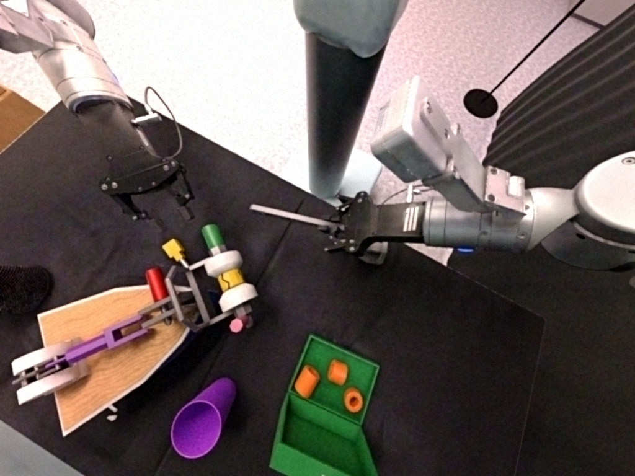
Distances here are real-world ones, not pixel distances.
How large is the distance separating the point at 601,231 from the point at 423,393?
370mm

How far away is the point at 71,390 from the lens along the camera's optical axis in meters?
0.243

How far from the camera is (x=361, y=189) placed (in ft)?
3.198

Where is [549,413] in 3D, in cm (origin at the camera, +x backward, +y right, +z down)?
(-48.9, 61.6, 46.7)

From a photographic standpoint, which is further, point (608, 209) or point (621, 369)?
point (621, 369)

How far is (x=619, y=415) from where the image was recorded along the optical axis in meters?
0.405

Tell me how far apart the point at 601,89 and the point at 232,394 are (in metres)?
1.713

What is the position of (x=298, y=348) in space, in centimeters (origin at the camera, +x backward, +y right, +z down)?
(-34.6, -3.6, 20.8)

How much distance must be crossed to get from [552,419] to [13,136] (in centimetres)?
206.2

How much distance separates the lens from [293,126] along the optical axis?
1327mm

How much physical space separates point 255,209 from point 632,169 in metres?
0.339

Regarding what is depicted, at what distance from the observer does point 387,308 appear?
0.372 meters

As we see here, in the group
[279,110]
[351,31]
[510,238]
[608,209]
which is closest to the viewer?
[608,209]

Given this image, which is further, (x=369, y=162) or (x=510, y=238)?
(x=369, y=162)

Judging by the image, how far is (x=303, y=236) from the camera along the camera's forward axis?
39.4 cm

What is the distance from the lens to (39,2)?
0.176 metres

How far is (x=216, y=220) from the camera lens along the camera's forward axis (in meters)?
0.391
